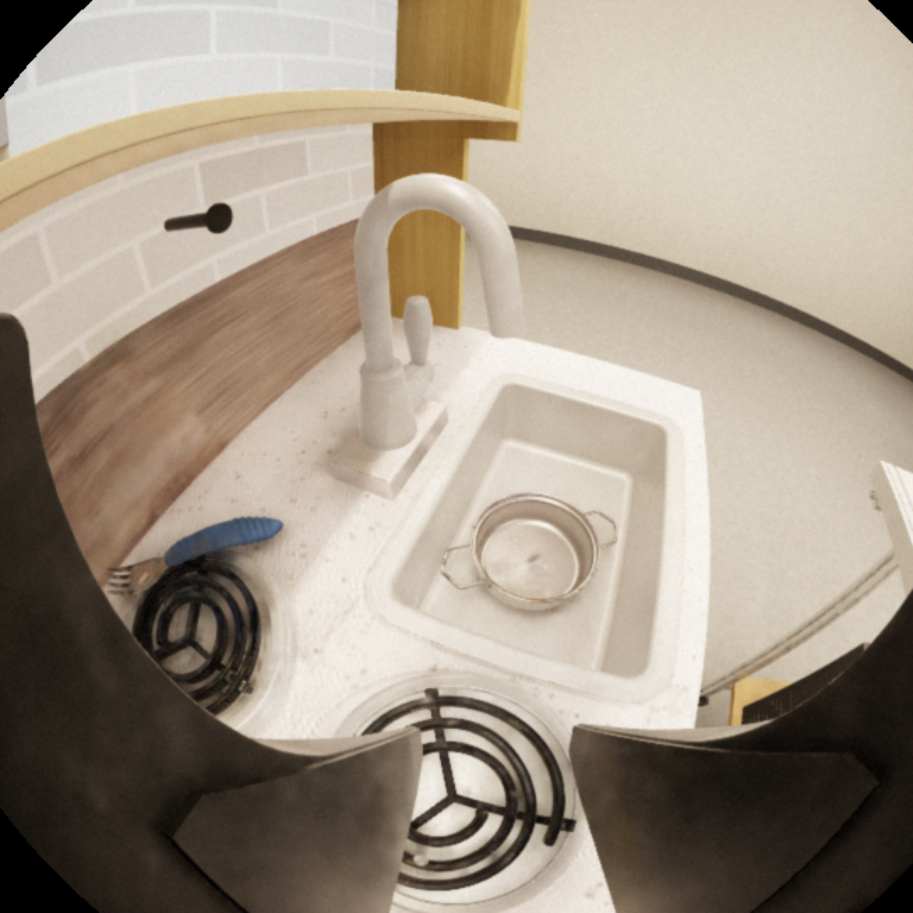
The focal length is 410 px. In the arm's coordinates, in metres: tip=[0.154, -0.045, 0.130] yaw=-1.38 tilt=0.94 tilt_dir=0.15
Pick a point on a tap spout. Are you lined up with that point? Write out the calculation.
Tap spout: pixel (497, 274)
Where the gripper would land, going straight down: (480, 756)
Gap right in the picture ≈ 0.001 m
Gap up in the picture ≈ 0.178 m
Picture right, in the arm's axes = (cos(yaw), sin(yaw)) = (cos(-1.38), sin(-1.38)) = (0.190, -0.982)
Picture up, in the arm's axes = (-sin(yaw), cos(yaw)) = (0.982, 0.190)
Move = gap right × picture right + gap up × picture up = 0.001 × (0.190, -0.982) + 0.178 × (0.982, 0.190) = (0.175, 0.033) m
New position = tip + move = (0.154, -0.045) + (0.175, 0.033) = (0.329, -0.012) m
Length of the move = √(0.175² + 0.033²) = 0.178 m
Lined up (within 0.02 m)? 0.178 ≥ 0.02, so no
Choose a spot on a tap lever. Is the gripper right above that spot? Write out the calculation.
Tap lever: pixel (416, 318)
Where the gripper would land, going straight down: (480, 756)
Gap right in the picture ≈ -0.049 m
Gap up in the picture ≈ 0.253 m
Picture right, in the arm's axes = (cos(yaw), sin(yaw)) = (cos(-1.38), sin(-1.38)) = (0.190, -0.982)
Picture up, in the arm's axes = (-sin(yaw), cos(yaw)) = (0.982, 0.190)
Move = gap right × picture right + gap up × picture up = -0.049 × (0.190, -0.982) + 0.253 × (0.982, 0.190) = (0.239, 0.096) m
New position = tip + move = (0.154, -0.045) + (0.239, 0.096) = (0.393, 0.051) m
Length of the move = √(0.239² + 0.096²) = 0.258 m
Lined up (within 0.02 m)? 0.258 ≥ 0.02, so no
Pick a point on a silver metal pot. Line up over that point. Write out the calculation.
Silver metal pot: pixel (517, 531)
Where the gripper would land, going straight down: (480, 756)
Gap right in the picture ≈ 0.035 m
Gap up in the picture ≈ 0.186 m
Picture right, in the arm's axes = (cos(yaw), sin(yaw)) = (cos(-1.38), sin(-1.38)) = (0.190, -0.982)
Picture up, in the arm's axes = (-sin(yaw), cos(yaw)) = (0.982, 0.190)
Move = gap right × picture right + gap up × picture up = 0.035 × (0.190, -0.982) + 0.186 × (0.982, 0.190) = (0.189, 0.001) m
New position = tip + move = (0.154, -0.045) + (0.189, 0.001) = (0.343, -0.044) m
Length of the move = √(0.189² + 0.001²) = 0.189 m
Lined up before moving (within 0.02 m)? 0.189 ≥ 0.02, so no
